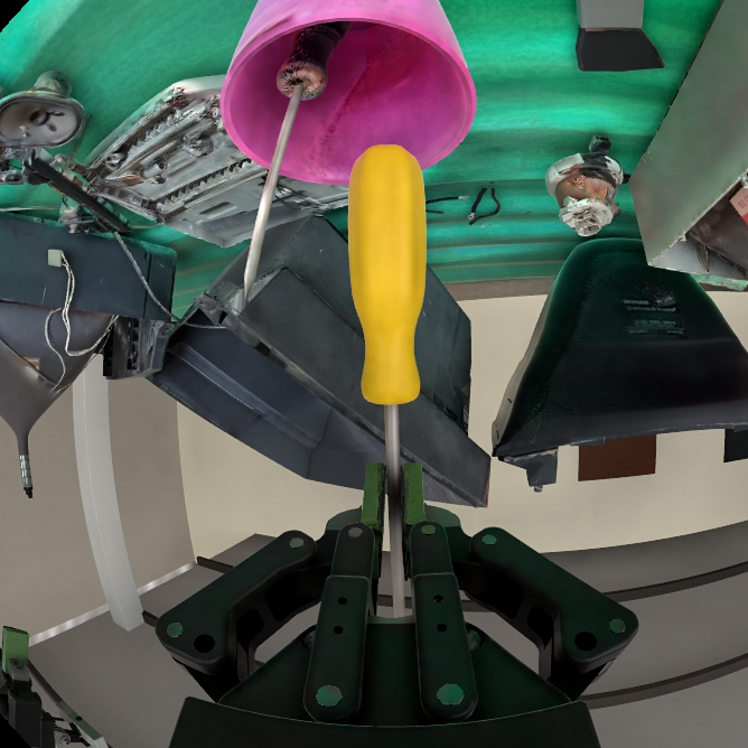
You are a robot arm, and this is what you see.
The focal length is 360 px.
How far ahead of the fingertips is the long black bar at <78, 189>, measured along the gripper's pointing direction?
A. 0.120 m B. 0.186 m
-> A.
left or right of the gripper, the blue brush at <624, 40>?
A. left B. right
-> B.
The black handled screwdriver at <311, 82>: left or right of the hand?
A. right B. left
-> B.
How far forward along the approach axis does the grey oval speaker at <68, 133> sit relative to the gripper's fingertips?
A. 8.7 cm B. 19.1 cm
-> A.
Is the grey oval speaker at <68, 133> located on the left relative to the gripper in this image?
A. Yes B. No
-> A.
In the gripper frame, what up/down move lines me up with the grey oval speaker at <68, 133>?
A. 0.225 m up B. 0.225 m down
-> A.
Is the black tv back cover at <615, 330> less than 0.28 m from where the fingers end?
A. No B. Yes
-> A.
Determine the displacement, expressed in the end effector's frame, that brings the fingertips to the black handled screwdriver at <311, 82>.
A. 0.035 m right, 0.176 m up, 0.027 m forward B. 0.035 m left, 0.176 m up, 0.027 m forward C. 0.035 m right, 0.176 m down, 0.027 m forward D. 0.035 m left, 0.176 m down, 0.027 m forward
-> B.
